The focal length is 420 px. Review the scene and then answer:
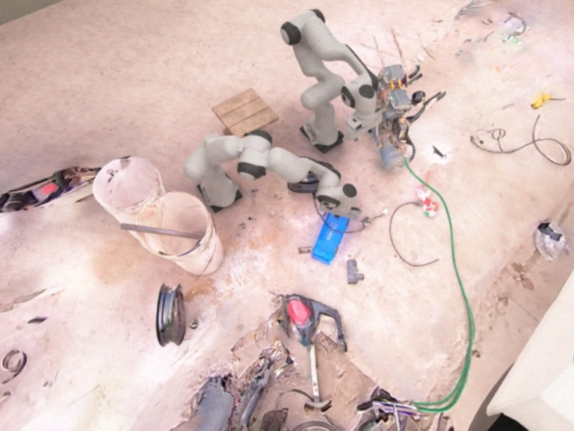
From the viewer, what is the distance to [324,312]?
1.984m

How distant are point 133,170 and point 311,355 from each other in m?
1.230

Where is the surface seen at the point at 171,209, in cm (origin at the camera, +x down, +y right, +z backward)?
(-2.6, -53.1, -197.2)

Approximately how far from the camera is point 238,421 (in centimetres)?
190.4

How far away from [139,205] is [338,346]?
1.105 meters

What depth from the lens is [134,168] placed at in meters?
2.073

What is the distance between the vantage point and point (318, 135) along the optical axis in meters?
2.315

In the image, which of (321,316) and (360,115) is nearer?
(360,115)

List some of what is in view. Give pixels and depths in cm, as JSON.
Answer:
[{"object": "pipe", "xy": [140, 228], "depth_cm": 178.2}, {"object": "blue grey air compressor", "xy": [389, 96], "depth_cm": 200.7}, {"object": "wooden stool", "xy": [250, 113], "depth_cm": 227.8}]

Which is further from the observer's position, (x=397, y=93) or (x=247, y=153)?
(x=397, y=93)

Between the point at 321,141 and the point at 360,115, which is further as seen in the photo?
the point at 321,141

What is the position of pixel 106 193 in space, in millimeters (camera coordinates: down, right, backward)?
(-104, -848, -2036)

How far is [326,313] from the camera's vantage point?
1.982m

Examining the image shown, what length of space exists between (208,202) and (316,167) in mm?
674

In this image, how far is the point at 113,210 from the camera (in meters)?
1.880

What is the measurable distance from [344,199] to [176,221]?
2.673 feet

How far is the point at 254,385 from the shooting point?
77.59 inches

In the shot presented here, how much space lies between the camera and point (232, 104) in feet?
7.633
